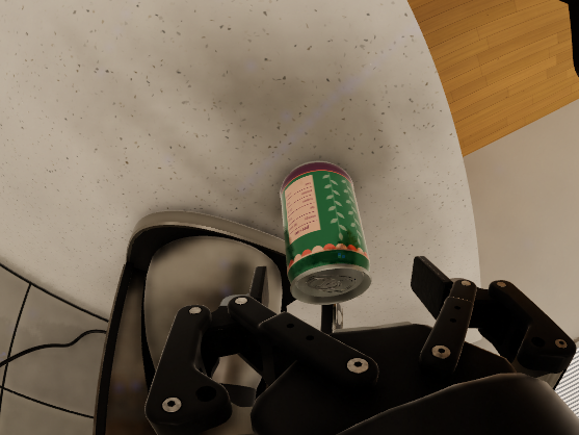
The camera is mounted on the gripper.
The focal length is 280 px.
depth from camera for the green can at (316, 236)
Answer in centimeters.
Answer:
About 16.4 cm.
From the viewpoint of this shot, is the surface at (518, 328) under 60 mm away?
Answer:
no
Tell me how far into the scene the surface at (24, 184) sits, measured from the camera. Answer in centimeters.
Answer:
The surface at (24, 184) sits about 20.1 cm away.
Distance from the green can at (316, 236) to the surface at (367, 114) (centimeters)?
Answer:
9.1 cm or so.
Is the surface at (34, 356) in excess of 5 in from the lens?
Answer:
yes
